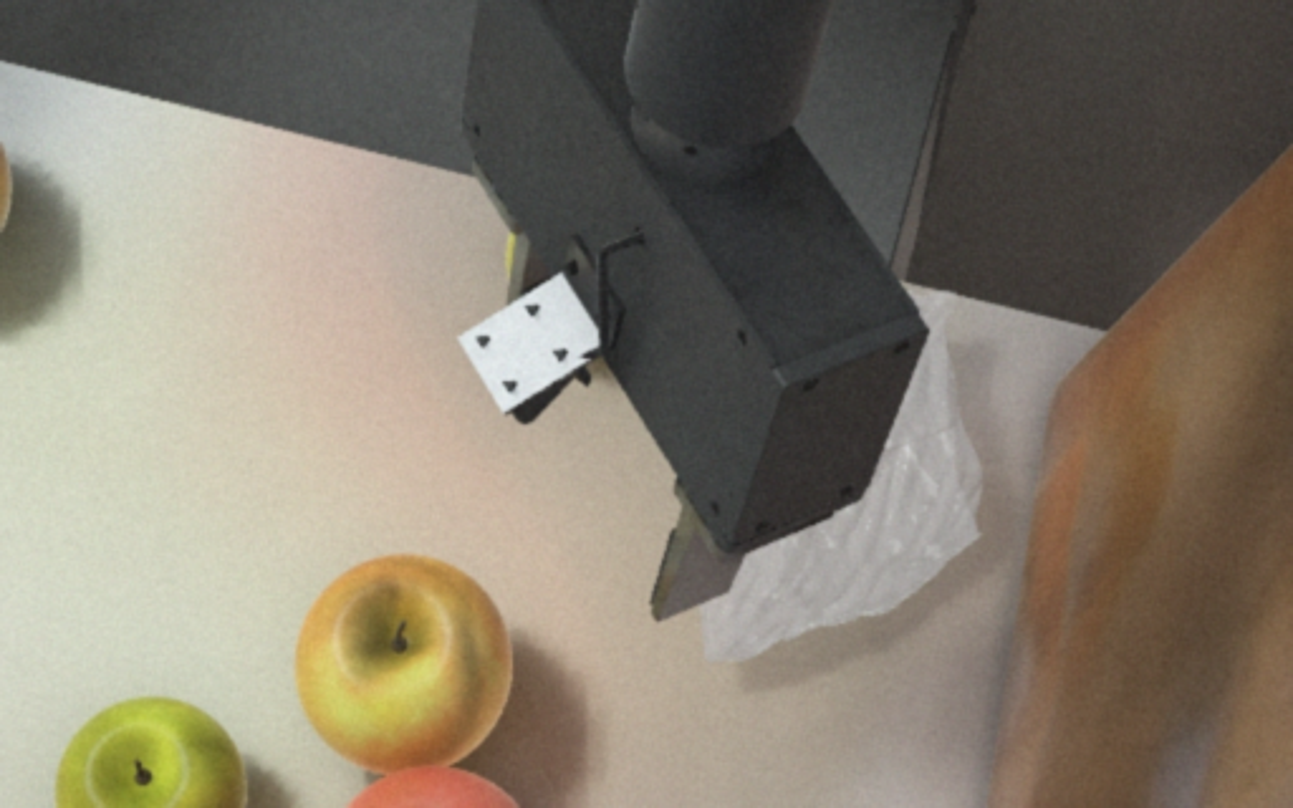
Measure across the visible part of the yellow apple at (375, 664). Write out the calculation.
Physical span ~ 7.4 cm
Edge pixels: (296, 664), (512, 664)
Apparent span = 512 - 296 = 216 px
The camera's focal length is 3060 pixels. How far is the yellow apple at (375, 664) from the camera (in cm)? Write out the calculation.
Distance = focal length * physical span / apparent span = 3060 * 7.4 / 216 = 104.8 cm
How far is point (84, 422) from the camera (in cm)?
114.0
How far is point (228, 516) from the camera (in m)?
1.13
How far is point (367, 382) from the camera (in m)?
1.15
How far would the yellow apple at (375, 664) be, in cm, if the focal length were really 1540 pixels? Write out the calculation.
Distance = focal length * physical span / apparent span = 1540 * 7.4 / 216 = 52.8 cm
